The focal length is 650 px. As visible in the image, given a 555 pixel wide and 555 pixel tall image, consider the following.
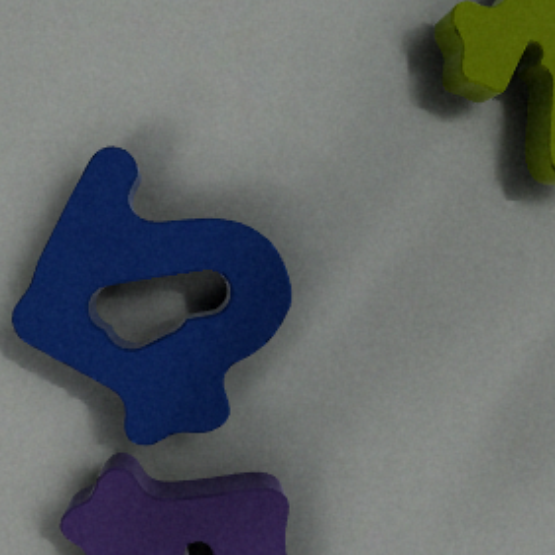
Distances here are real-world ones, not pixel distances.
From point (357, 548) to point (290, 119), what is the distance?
2.73 inches

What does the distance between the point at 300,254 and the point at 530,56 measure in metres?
0.051

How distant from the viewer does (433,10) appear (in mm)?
100

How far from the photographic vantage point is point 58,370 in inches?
3.67

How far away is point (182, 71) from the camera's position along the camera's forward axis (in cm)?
9.5

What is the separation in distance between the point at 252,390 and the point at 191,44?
2.12 inches

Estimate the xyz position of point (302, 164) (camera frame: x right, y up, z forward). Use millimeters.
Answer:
(4, 17, 97)

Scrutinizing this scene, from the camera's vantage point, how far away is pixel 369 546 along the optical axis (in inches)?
3.97

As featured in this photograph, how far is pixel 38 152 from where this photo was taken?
0.301ft

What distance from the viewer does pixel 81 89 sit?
9.2 centimetres

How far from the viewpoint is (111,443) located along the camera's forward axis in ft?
0.310

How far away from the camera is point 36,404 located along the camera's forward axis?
9.3cm

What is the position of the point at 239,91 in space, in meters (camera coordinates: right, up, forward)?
(-0.005, 0.028, 0.096)

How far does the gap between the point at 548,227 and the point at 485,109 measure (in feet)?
0.072

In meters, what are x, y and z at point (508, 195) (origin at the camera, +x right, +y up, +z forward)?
(0.038, 0.014, 0.102)

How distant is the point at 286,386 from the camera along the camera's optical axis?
98 millimetres
